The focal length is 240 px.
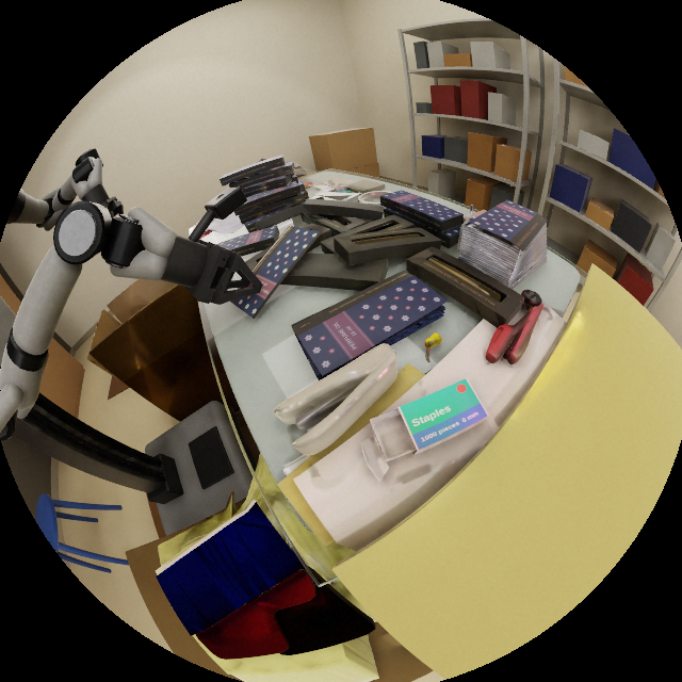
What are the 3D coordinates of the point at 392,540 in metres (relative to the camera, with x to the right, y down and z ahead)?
(0.037, 0.141, 0.130)

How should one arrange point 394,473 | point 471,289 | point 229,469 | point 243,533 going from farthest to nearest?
point 229,469 > point 471,289 > point 243,533 > point 394,473

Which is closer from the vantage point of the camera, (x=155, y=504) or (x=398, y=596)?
(x=398, y=596)

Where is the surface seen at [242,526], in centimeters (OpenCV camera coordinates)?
(-11.0, 20.8, 20.2)

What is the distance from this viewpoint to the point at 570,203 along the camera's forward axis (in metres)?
0.87

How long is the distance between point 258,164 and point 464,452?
0.66m

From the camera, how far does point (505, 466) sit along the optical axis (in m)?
0.14

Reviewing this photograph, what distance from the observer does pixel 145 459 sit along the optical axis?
56.4 cm

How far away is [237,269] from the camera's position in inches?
10.77

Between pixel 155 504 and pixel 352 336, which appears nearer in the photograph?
pixel 352 336

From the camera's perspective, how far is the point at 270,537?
0.19 metres

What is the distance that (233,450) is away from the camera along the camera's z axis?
739mm

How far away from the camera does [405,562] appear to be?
118 mm

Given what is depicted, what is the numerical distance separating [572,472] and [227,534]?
1.166 feet

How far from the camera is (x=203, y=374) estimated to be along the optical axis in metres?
0.80

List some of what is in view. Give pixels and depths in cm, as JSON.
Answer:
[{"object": "blue floral box", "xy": [277, 257], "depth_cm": 35.7}, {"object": "cream stapler", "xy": [322, 399], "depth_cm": 21.1}]

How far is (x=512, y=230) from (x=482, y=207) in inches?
71.75

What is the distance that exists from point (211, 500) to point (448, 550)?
812 mm
